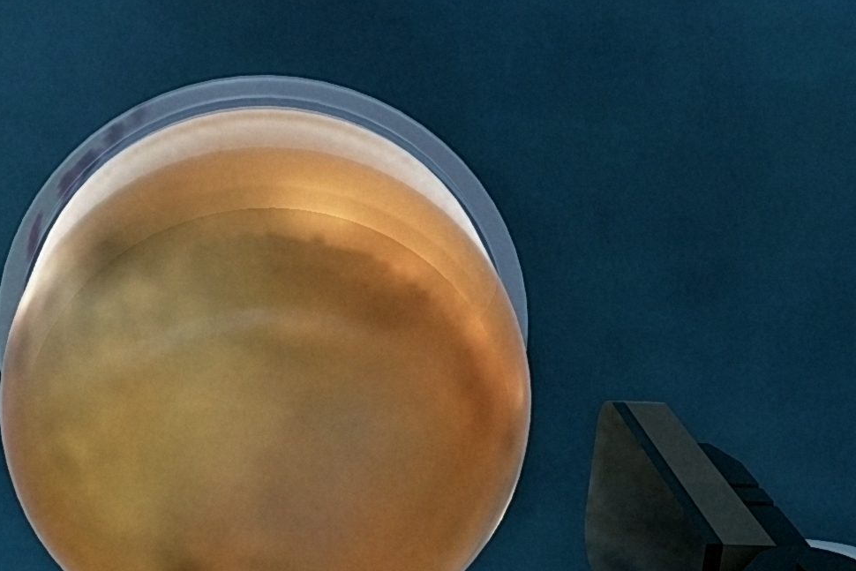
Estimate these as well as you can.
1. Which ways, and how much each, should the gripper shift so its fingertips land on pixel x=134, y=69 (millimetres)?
Travel 19 mm left, 42 mm up and 45 mm forward.
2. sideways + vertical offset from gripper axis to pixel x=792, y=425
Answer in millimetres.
In the gripper's frame, pointing the fingers straight at pixel x=792, y=425 calls for a shift of 92 mm right and 20 mm down.
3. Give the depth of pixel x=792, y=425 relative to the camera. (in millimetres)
Roughly 205 mm from the viewpoint.
